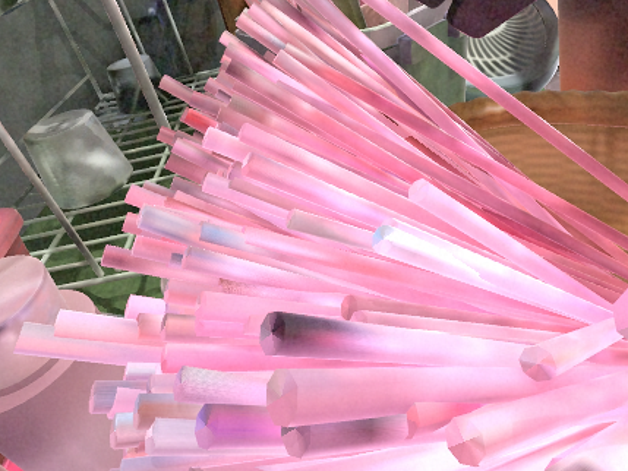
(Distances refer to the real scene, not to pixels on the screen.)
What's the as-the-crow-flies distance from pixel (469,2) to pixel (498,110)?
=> 147 mm.
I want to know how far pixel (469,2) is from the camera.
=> 104 mm.
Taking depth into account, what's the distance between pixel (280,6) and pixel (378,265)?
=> 126 mm.
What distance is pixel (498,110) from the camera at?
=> 237 mm.
